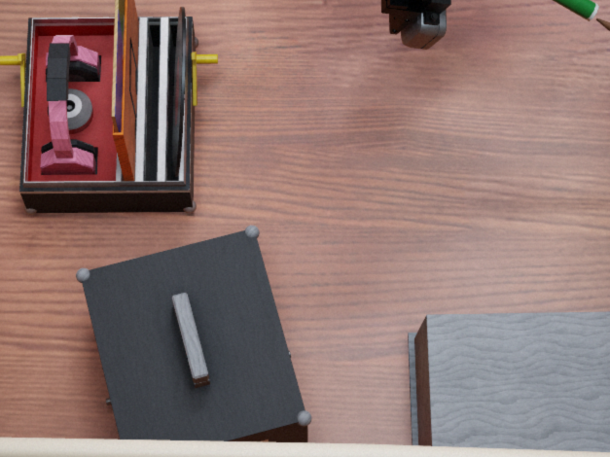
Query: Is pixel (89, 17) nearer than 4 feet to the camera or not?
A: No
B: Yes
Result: A: No
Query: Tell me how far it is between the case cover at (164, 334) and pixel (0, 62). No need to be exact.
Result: 1 foot.
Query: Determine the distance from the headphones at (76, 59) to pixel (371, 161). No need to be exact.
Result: 1 foot.
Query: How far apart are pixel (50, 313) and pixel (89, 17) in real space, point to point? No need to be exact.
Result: 1 foot.
